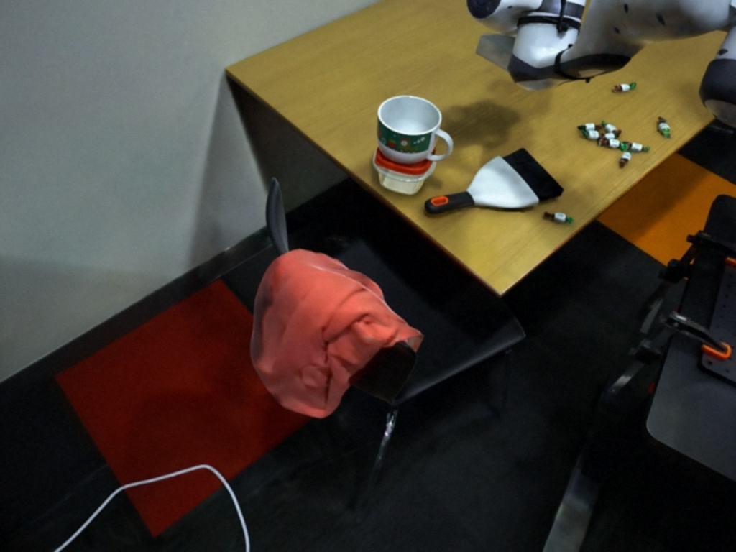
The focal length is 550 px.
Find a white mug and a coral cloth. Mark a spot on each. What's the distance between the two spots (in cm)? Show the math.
White mug: at (416, 143), depth ≈ 101.0 cm
Coral cloth: at (354, 325), depth ≈ 85.4 cm
Offset in the image plane ≈ 34.0 cm
Depth offset = 101.0 - 85.4 = 15.6 cm
Distance = sqrt(offset in the image plane^2 + depth offset^2) = sqrt(34.0^2 + 15.6^2) = 37.4 cm
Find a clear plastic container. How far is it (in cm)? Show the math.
Position in the image: (397, 186)
Opposite edges: (375, 169), (425, 179)
Size in pixels = sqrt((425 - 375)^2 + (179 - 169)^2) = 51 px
Physical size ≈ 10.1 cm
Depth = focal length * physical size / size in pixels = 550 * 10.1 / 51 = 108.9 cm
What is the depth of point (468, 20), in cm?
156.2
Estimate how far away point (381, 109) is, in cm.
104.3
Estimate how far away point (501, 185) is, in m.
1.130
